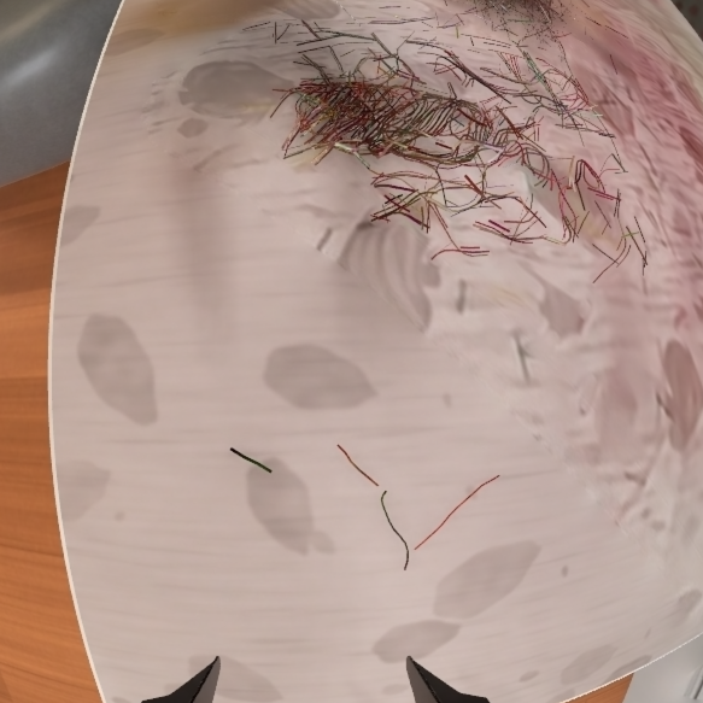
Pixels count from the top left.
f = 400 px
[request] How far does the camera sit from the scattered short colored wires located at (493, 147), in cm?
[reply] About 19.6 cm
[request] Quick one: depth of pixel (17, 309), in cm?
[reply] About 43.7 cm
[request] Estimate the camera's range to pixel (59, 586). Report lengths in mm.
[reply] About 398 mm
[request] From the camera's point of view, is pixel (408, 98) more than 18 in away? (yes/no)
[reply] No
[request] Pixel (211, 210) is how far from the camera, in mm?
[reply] About 177 mm
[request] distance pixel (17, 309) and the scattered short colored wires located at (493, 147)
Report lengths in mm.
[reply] About 606 mm
